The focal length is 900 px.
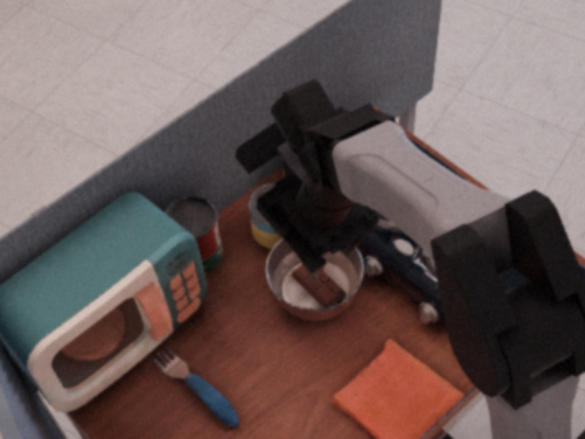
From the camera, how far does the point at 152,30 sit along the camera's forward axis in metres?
2.47

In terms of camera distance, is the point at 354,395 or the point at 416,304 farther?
the point at 416,304

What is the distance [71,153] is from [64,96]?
20.4cm

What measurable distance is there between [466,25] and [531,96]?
29.3cm

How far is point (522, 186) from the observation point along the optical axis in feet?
6.89

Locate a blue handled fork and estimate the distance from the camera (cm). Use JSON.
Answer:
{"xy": [193, 382], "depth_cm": 104.7}

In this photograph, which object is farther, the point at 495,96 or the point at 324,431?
the point at 495,96

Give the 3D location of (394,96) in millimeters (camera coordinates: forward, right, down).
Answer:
(1374, 154, -186)

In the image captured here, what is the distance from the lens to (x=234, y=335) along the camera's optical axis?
1.10 meters

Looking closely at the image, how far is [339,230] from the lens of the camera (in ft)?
3.21

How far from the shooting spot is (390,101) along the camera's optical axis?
1.38 metres

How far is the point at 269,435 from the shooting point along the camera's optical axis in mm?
1024

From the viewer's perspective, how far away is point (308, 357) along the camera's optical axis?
107.8 cm

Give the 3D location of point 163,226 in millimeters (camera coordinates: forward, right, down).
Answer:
(1013, -145, 8)

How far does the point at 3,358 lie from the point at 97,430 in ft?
0.45

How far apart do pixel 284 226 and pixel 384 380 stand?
0.711ft

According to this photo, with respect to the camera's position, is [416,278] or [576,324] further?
[416,278]

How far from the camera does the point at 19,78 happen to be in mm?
2391

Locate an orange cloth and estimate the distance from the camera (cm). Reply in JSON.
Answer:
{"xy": [401, 394], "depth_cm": 103.4}
